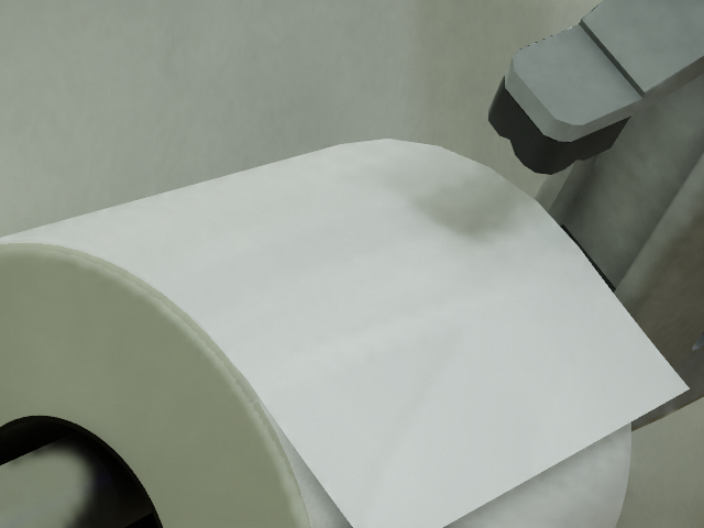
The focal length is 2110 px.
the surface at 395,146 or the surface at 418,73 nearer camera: surface at 395,146
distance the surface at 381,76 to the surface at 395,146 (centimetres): 19.1
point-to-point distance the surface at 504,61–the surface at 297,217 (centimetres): 33.5
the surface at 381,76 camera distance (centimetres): 60.0
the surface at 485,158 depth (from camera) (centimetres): 68.1
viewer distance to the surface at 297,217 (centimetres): 36.3
